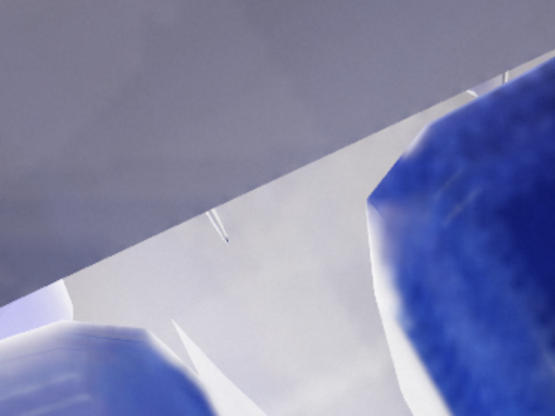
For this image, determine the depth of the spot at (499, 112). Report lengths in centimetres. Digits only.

14.6

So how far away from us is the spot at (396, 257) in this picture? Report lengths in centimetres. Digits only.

14.6

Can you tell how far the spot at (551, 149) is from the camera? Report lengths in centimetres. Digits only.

14.0

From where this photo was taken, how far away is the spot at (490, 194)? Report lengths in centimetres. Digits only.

14.0

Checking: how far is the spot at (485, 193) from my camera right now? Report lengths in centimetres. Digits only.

14.0

